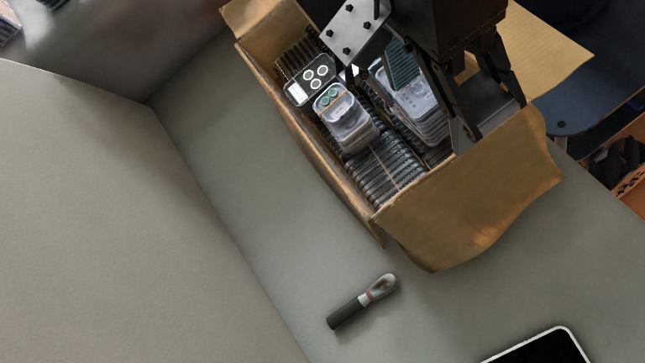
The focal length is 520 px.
Input: Looking at this photo, what's the depth of the spot at pixel (269, 137)? (in centimeters)
Output: 87.7cm.
Input: How far away does the spot at pixel (87, 337) sit from the point where this was shot? (in centimeters)
Output: 50.1cm.
Input: Could you tell me how far apart the spot at pixel (621, 101) and the spot at pixel (269, 137) really are? (in centimeters)
Output: 56.7cm.
Input: Who's closer to the camera, the spot at pixel (167, 103) or the spot at pixel (514, 335)?
Output: The spot at pixel (514, 335).
Input: Report the depth value at the spot at pixel (246, 281). (in centimeters)
Output: 75.3cm.
Input: Find the depth of the spot at pixel (558, 14). (in centimeters)
Output: 86.6cm.
